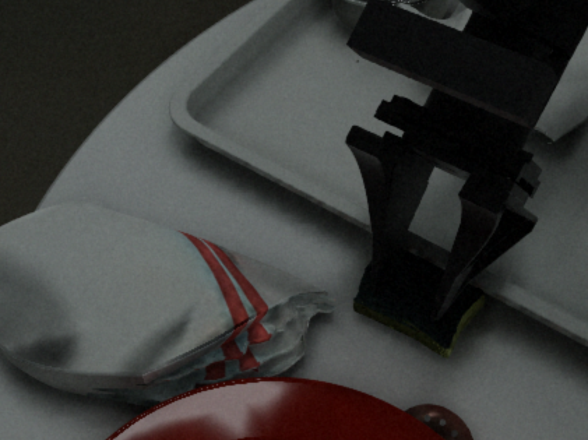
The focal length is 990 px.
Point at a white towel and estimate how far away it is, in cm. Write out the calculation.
Location: (219, 305)
Endpoints: (115, 400), (168, 227)
Size in pixels = √((168 − 115)² + (400 − 227)²) = 181 px
Actual size ≈ 11.3 cm
Depth = focal length × actual size / size in pixels = 990 × 11.3 / 181 = 61.8 cm
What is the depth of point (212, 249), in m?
0.61
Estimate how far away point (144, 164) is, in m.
0.71
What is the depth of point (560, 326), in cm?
55.1
